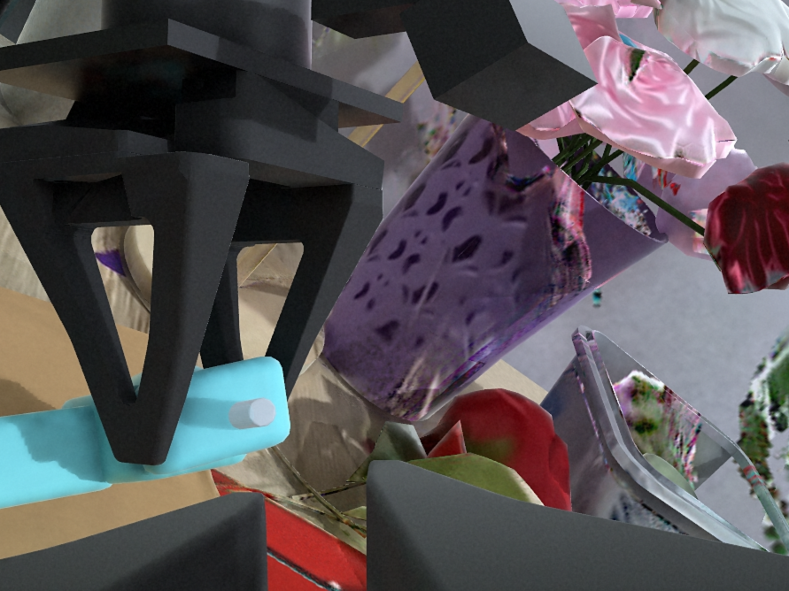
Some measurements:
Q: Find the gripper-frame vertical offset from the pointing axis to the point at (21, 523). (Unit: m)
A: 0.130 m down
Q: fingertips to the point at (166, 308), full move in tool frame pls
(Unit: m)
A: 0.045 m left, then 0.029 m down, then 0.165 m forward
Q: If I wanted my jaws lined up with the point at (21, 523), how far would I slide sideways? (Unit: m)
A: 0.115 m left
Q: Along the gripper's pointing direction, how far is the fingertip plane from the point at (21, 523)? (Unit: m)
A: 0.251 m
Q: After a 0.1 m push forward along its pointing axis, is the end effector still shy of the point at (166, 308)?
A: Yes
